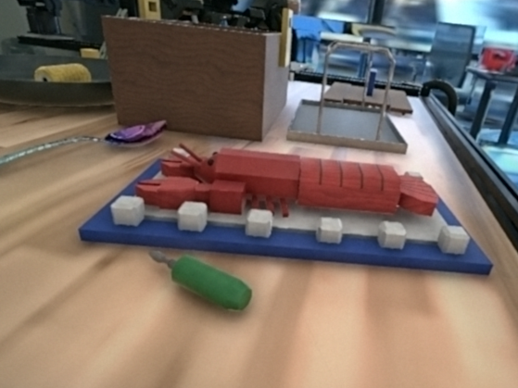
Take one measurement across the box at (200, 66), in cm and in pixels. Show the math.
Physical span ≈ 22.9 cm
Edge pixels: (107, 56), (288, 77)
Span in the image = √((288 − 107)² + (77 − 56)²) = 182 px
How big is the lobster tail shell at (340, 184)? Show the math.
Physical span ≈ 6.3 cm
Edge pixels: (300, 181), (401, 190)
Span in the image = √((401 − 300)² + (190 − 181)²) = 101 px
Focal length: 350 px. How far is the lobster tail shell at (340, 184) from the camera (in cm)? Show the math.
Distance from the camera = focal length × physical span ÷ span in the image = 350 × 6.3 ÷ 101 = 21.8 cm
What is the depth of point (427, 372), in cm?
13.8
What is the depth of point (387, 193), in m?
0.217
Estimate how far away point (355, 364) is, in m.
0.138
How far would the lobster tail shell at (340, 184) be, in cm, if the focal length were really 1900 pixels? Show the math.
Distance from the camera = focal length × physical span ÷ span in the image = 1900 × 6.3 ÷ 101 = 118.5 cm
